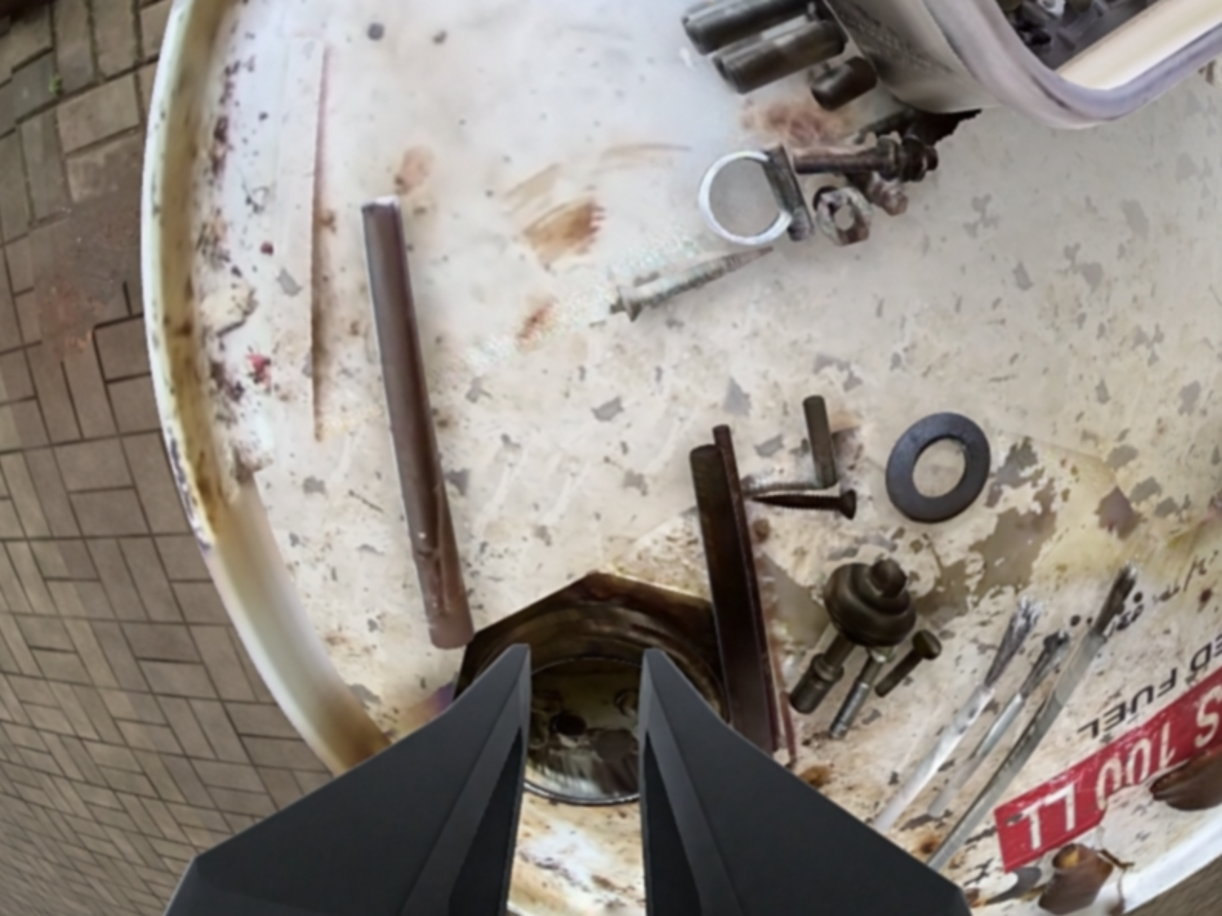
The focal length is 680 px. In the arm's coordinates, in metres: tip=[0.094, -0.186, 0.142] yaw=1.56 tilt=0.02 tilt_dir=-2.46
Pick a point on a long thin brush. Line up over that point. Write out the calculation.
Long thin brush: at (1024, 752)
Where the gripper would land: (593, 537)
Error right in the picture: about 0.150 m
Error up in the picture: about -0.076 m
Picture right, in the arm's axes = (cos(yaw), sin(yaw)) = (cos(1.56), sin(1.56)) = (0.011, 1.000)
Picture up, in the arm's axes = (-sin(yaw), cos(yaw)) = (-1.000, 0.011)
Move = error right * picture right + error up * picture up = 0.150 * (0.011, 1.000) + (-0.076) * (-1.000, 0.011) = (0.078, 0.149) m
New position = tip + move = (0.094, -0.186) + (0.078, 0.149) = (0.172, -0.037) m
Distance to move = sqrt(0.078^2 + 0.149^2) = 0.168 m
Lined up before moving (within 0.02 m)? 0.168 >= 0.02, so no
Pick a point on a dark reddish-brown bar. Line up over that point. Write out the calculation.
Dark reddish-brown bar: at (741, 600)
Where the gripper would land: (593, 537)
Error right in the picture: about 0.036 m
Error up in the picture: about -0.011 m
Picture right, in the arm's axes = (cos(yaw), sin(yaw)) = (cos(1.56), sin(1.56)) = (0.011, 1.000)
Picture up, in the arm's axes = (-sin(yaw), cos(yaw)) = (-1.000, 0.011)
Move = error right * picture right + error up * picture up = 0.036 * (0.011, 1.000) + (-0.011) * (-1.000, 0.011) = (0.011, 0.036) m
New position = tip + move = (0.094, -0.186) + (0.011, 0.036) = (0.105, -0.150) m
Distance to move = sqrt(0.011^2 + 0.036^2) = 0.038 m
Lined up before moving (within 0.02 m)? 0.038 >= 0.02, so no
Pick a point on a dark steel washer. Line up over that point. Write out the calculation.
Dark steel washer: at (970, 434)
Where the gripper would land: (593, 537)
Error right in the picture: about 0.091 m
Error up in the picture: about 0.032 m
Picture right, in the arm's axes = (cos(yaw), sin(yaw)) = (cos(1.56), sin(1.56)) = (0.011, 1.000)
Picture up, in the arm's axes = (-sin(yaw), cos(yaw)) = (-1.000, 0.011)
Move = error right * picture right + error up * picture up = 0.091 * (0.011, 1.000) + 0.032 * (-1.000, 0.011) = (-0.031, 0.091) m
New position = tip + move = (0.094, -0.186) + (-0.031, 0.091) = (0.063, -0.095) m
Distance to move = sqrt((-0.031)^2 + 0.091^2) = 0.096 m
Lined up before moving (within 0.02 m)? 0.096 >= 0.02, so no
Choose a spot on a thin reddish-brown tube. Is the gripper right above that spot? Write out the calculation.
Thin reddish-brown tube: at (414, 438)
Where the gripper would land: (593, 537)
Error right in the picture: about -0.040 m
Error up in the picture: about 0.028 m
Picture right, in the arm's axes = (cos(yaw), sin(yaw)) = (cos(1.56), sin(1.56)) = (0.011, 1.000)
Picture up, in the arm's axes = (-sin(yaw), cos(yaw)) = (-1.000, 0.011)
Move = error right * picture right + error up * picture up = -0.040 * (0.011, 1.000) + 0.028 * (-1.000, 0.011) = (-0.028, -0.040) m
New position = tip + move = (0.094, -0.186) + (-0.028, -0.040) = (0.066, -0.226) m
Distance to move = sqrt((-0.028)^2 + (-0.040)^2) = 0.049 m
Lined up (within 0.02 m)? 0.049 >= 0.02, so no
